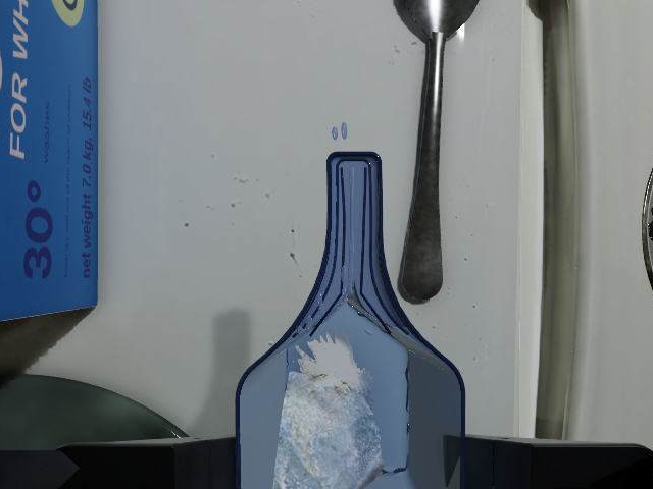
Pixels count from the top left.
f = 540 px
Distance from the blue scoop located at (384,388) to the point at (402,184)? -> 3.7 inches
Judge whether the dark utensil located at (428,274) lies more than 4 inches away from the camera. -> yes
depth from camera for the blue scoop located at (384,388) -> 8.6 inches
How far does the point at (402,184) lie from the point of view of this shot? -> 10.0 inches
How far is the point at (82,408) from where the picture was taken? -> 9.7 inches
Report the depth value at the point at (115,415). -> 9.7 inches
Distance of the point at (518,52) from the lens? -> 10.4 inches
